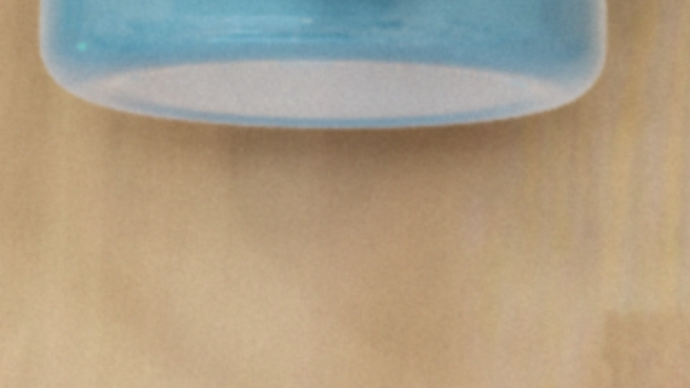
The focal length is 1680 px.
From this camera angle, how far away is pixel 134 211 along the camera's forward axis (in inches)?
11.27

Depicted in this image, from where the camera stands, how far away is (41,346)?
284 millimetres

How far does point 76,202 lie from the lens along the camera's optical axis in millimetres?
287

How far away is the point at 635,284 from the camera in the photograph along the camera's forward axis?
0.278 metres

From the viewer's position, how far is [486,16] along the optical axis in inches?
8.31

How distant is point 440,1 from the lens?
208 millimetres

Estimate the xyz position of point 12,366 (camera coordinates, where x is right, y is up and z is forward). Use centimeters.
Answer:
(-5.5, -2.9, 28.4)

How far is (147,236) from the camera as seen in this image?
0.936 ft

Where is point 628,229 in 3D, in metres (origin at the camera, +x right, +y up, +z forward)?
(0.048, -0.006, 0.279)

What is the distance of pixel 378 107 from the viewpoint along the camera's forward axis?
260 mm

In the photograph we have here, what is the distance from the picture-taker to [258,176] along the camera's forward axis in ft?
0.937
